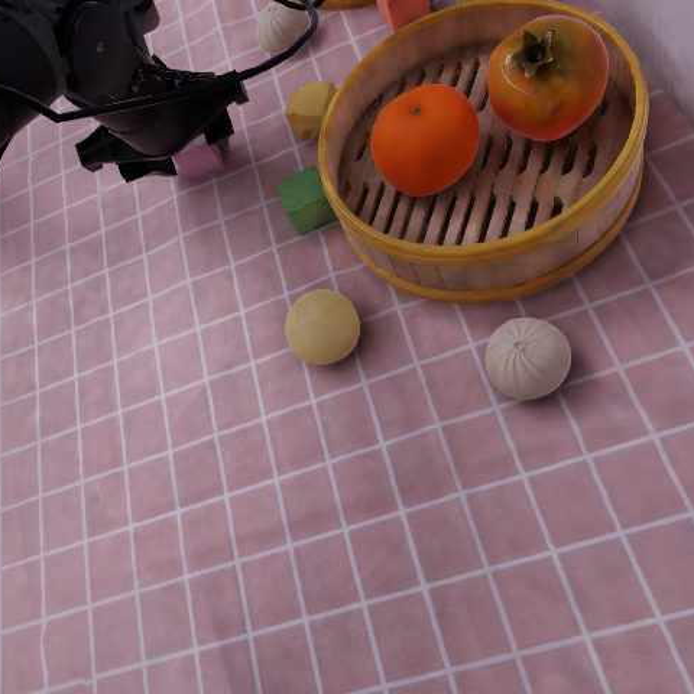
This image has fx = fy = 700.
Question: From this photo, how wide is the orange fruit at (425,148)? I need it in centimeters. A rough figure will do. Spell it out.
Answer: eight centimetres

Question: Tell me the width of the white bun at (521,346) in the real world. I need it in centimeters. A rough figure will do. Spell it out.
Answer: five centimetres

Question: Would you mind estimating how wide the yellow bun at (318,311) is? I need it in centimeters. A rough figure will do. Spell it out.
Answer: five centimetres

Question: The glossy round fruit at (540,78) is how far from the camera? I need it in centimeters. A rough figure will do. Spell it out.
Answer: forty-four centimetres

